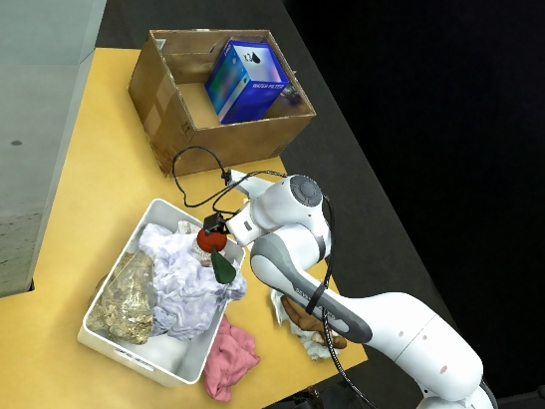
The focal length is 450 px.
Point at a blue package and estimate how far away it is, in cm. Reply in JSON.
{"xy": [248, 79], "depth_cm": 144.8}
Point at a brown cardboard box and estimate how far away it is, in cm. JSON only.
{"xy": [188, 62], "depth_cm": 154.7}
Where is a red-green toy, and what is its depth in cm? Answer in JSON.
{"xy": [226, 267], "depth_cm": 114.3}
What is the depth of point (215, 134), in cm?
129.7
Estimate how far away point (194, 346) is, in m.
1.157
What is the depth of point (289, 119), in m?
1.423
